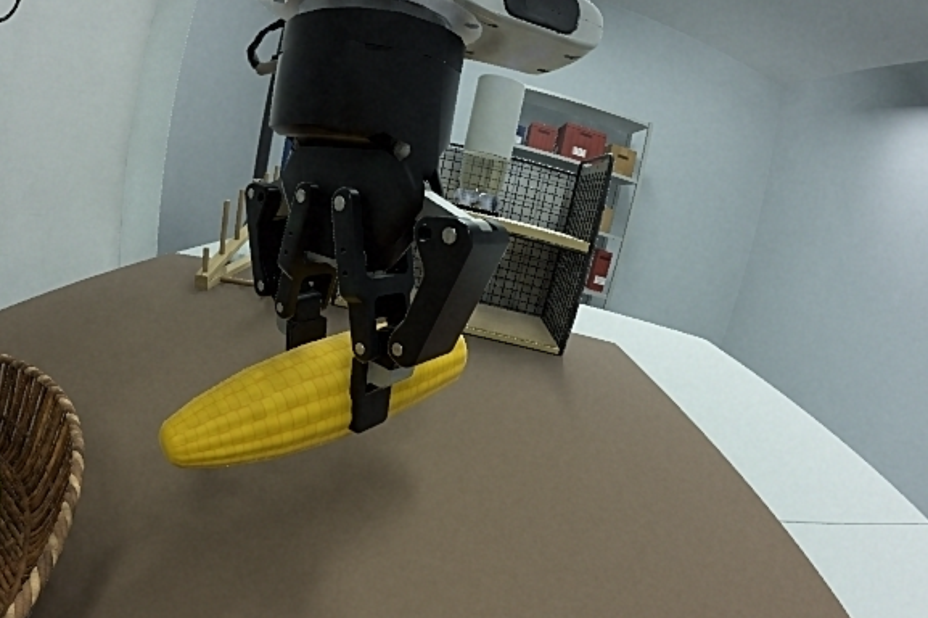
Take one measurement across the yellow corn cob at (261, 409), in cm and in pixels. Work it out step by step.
Real size ~ 3.9 cm
Edges: (248, 367), (276, 458)
Size in pixels = sqrt((276 - 248)**2 + (458 - 367)**2) = 95 px
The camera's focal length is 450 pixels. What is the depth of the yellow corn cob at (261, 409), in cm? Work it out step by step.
Depth = focal length * real size / size in pixels = 450 * 3.9 / 95 = 18.5 cm
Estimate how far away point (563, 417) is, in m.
0.392
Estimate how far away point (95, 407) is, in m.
0.254
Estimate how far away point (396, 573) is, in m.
0.195
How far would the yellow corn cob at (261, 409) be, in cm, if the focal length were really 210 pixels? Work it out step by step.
Depth = focal length * real size / size in pixels = 210 * 3.9 / 95 = 8.6 cm
